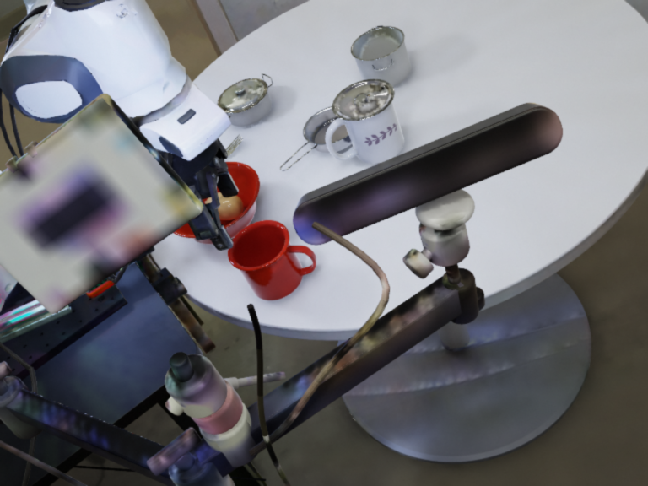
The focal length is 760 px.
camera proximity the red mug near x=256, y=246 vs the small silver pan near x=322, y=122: The red mug.
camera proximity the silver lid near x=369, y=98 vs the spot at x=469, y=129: The spot at x=469, y=129.
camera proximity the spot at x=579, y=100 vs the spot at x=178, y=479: The spot at x=178, y=479.
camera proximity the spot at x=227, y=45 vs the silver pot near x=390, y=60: The silver pot near x=390, y=60.
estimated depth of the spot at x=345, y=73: 1.42 m.
